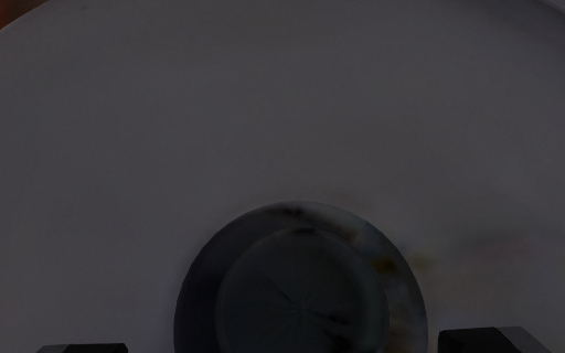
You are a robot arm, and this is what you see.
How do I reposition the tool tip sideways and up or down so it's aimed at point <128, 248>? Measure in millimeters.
left by 40 mm and up by 15 mm
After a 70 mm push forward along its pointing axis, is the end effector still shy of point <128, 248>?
no
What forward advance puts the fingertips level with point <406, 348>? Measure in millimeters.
12 mm
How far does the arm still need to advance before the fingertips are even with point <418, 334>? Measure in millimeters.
14 mm
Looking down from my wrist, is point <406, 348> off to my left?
no
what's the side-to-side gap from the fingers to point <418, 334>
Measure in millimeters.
right by 31 mm
